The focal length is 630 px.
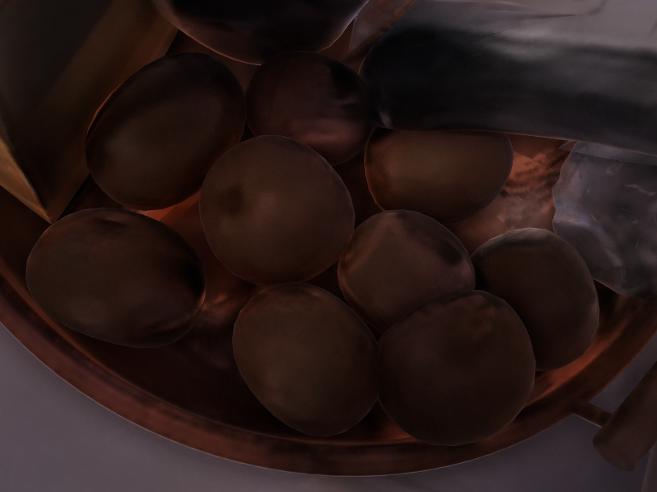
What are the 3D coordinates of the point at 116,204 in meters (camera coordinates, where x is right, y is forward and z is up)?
(-0.072, 0.213, 0.014)

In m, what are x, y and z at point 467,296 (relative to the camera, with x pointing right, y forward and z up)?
(0.040, 0.181, -0.014)

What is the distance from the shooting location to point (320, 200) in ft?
0.577

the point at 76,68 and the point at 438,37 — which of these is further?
the point at 438,37

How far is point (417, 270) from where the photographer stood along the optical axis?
7.28 inches

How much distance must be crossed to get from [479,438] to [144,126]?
13.0cm

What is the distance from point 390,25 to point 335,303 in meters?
0.122

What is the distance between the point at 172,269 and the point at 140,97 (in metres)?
0.050

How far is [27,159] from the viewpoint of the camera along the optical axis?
163mm

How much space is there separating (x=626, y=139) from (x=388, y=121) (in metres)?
0.070

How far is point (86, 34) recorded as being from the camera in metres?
0.158

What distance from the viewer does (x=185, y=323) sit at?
180 millimetres

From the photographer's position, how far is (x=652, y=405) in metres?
0.172

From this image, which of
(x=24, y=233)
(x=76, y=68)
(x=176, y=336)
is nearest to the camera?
(x=76, y=68)

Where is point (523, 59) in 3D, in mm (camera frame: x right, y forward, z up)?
(54, 177, 52)

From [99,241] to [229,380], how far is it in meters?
0.066

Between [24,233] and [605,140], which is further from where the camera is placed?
[24,233]

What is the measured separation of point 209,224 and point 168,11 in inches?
2.51

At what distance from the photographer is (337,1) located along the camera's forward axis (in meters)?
0.181

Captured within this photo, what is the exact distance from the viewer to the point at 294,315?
17.7 cm

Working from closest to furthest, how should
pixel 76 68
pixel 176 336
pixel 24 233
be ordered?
1. pixel 76 68
2. pixel 176 336
3. pixel 24 233

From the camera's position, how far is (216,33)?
19.5 cm

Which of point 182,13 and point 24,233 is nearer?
point 182,13
